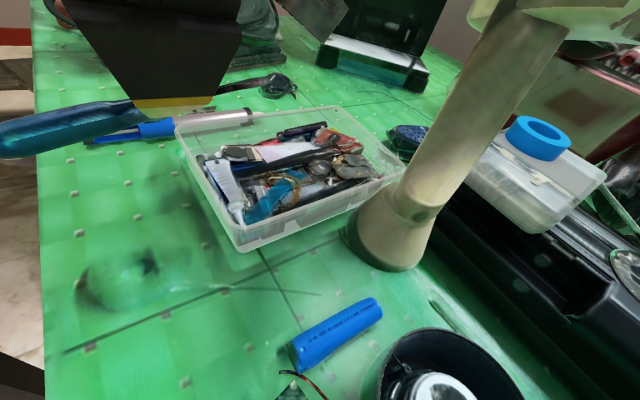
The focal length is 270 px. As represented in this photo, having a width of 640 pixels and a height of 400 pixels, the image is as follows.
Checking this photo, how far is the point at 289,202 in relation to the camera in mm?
234

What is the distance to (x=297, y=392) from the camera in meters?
0.160

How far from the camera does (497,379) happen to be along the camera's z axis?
0.175m

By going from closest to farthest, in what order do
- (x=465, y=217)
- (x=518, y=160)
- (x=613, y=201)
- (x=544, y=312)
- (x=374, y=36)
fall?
(x=544, y=312) < (x=518, y=160) < (x=465, y=217) < (x=613, y=201) < (x=374, y=36)

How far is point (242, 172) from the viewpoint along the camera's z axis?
0.251 metres

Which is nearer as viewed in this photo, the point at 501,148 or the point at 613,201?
the point at 501,148

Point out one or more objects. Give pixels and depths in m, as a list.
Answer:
- blue cylinder battery [318,345]: 0.180 m
- blue tape roll [539,132]: 0.274 m
- blue screwdriver [27,132]: 0.130 m

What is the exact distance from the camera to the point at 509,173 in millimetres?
227

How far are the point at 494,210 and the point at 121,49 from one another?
298mm

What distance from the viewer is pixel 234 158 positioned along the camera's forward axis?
10.33 inches

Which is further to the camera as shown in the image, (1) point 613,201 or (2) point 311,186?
(1) point 613,201

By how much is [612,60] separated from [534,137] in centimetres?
27.1

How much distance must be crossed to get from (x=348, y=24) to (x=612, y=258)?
58.4cm

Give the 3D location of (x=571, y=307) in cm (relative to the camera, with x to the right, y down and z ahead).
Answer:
(19.6, 8.4, 21.0)

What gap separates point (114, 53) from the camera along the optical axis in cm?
10.0

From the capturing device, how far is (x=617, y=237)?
24.7cm

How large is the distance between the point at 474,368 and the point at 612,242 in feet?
0.592

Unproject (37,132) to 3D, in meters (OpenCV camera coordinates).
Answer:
(-0.138, -0.033, 0.131)
